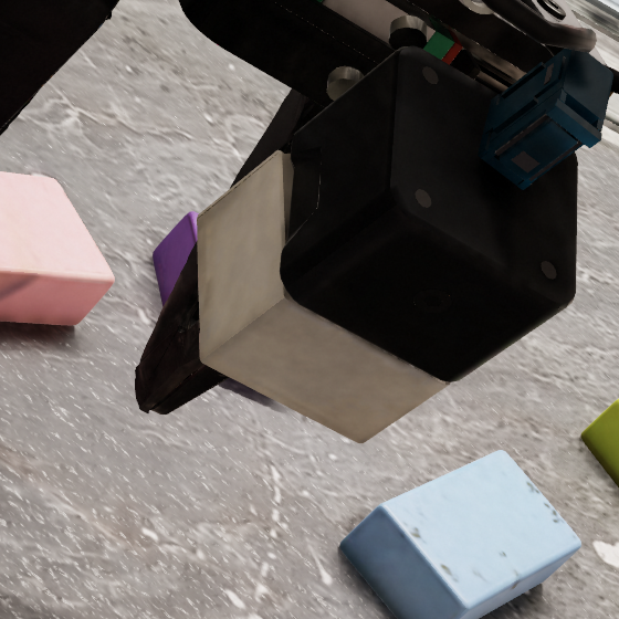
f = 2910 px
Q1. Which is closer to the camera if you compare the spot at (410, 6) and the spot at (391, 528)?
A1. the spot at (410, 6)

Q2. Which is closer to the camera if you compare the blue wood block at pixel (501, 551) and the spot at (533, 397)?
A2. the blue wood block at pixel (501, 551)

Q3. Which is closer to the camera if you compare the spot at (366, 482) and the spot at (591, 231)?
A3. the spot at (366, 482)

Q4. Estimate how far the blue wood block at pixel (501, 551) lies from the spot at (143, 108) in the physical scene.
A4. 144 mm

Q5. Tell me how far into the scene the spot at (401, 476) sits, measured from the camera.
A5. 648 mm

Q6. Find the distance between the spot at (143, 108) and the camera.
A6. 688 mm

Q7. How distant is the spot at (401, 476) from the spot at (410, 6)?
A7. 202 mm

